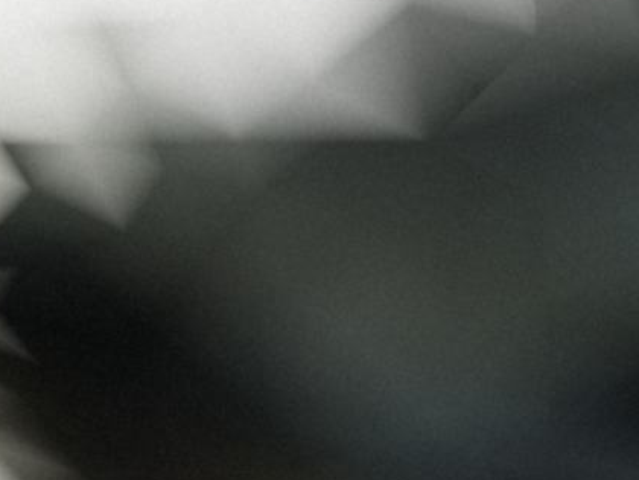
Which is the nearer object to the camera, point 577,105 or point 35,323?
point 577,105

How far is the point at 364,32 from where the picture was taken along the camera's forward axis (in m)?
0.304

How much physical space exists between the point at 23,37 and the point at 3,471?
0.651 m

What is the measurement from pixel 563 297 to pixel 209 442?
1.332 ft

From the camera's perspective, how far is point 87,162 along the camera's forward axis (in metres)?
0.400

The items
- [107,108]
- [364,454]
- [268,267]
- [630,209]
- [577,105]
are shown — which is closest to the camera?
[577,105]

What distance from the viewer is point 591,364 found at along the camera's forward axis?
1.306 ft

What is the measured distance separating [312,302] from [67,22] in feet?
0.852

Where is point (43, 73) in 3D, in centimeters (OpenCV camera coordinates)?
(-19.0, -11.4, 36.6)

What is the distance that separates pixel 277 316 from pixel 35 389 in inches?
13.48

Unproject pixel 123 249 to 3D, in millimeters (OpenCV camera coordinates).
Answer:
(-164, 8, 442)

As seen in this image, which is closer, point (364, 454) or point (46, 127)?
point (46, 127)

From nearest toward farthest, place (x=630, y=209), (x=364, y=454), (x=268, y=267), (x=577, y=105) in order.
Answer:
(x=577, y=105)
(x=630, y=209)
(x=268, y=267)
(x=364, y=454)

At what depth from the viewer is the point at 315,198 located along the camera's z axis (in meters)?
0.372

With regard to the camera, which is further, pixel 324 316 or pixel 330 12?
pixel 324 316

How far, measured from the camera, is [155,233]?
424 mm

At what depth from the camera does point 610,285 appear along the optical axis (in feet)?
1.170

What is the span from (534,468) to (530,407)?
0.085 metres

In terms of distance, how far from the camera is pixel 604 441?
1.442 feet

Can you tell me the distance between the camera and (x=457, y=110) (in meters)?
0.316

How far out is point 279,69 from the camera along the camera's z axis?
1.072ft

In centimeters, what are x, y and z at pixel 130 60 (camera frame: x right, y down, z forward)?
(-12.3, -11.6, 34.6)

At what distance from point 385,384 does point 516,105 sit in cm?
26.4
